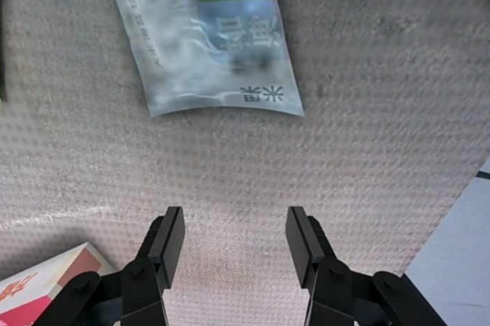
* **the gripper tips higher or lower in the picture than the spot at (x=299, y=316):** higher
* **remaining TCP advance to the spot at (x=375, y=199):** 7.8 centimeters
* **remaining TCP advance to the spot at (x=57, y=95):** 8.0 centimeters
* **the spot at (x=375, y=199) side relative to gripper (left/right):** right
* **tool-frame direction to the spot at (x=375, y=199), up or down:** down
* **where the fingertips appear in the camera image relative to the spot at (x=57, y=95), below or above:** below
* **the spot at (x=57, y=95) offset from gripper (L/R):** left 13.4 centimeters
